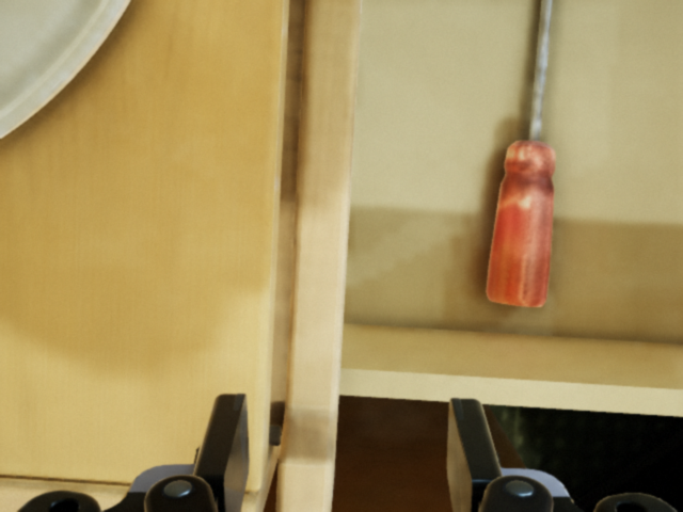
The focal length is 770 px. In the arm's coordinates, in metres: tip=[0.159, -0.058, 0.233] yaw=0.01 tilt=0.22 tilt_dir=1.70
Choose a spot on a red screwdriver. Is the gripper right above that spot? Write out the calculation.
Red screwdriver: pixel (528, 287)
Going straight down, the gripper lands at: (355, 282)
Offset right in the image ≈ 0.091 m
Offset up in the image ≈ 0.003 m
Image right, in the arm's axes = (cos(yaw), sin(yaw)) = (cos(0.01), sin(0.01)) = (1.000, 0.010)
Image up, in the arm's axes = (-sin(yaw), cos(yaw)) = (-0.010, 1.000)
Move = offset right * image right + offset up * image up = 0.091 * (1.000, 0.010) + 0.003 * (-0.010, 1.000) = (0.091, 0.004) m
New position = tip + move = (0.159, -0.058) + (0.091, 0.004) = (0.250, -0.054) m
Distance to move = sqrt(0.091^2 + 0.004^2) = 0.091 m
Lined up (within 0.02 m)? 0.091 >= 0.02, so no
